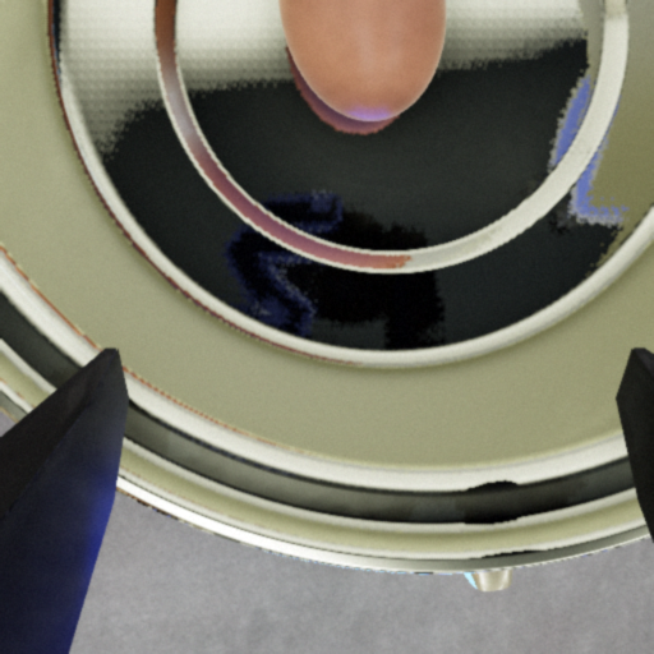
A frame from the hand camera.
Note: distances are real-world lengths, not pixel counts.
Input: How far apart, point to point, are pixel (307, 257) and pixel (404, 219)? Don't use digits.
Output: thirty-two millimetres
Input: Camera-to-pixel (219, 585) range? Don't use digits.
Output: two hundred eighty-nine millimetres
Input: Work out how far pixel (404, 219) is from the camera's viewpoint. Don't use digits.
Output: two hundred thirty-one millimetres
